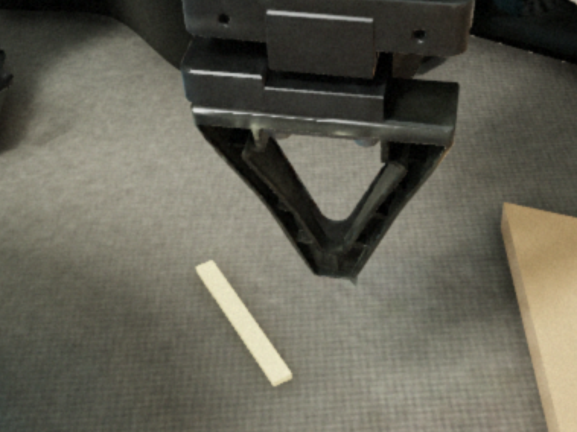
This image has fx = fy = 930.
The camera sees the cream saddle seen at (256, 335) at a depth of 36.2 centimetres.
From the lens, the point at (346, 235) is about 26.7 centimetres away.
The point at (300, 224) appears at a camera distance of 25.8 centimetres.
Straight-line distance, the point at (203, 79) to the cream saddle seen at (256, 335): 16.7 centimetres.
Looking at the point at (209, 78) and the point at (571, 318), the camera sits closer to the point at (209, 78).
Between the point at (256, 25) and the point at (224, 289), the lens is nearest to the point at (256, 25).
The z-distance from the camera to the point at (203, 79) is 21.5 centimetres.
